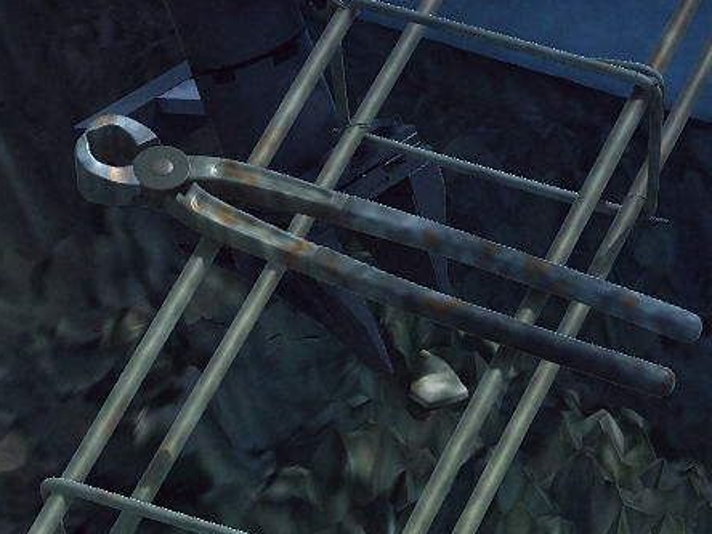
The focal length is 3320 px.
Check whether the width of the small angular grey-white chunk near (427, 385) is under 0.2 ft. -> Yes.
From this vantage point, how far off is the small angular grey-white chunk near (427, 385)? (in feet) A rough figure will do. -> 5 ft.
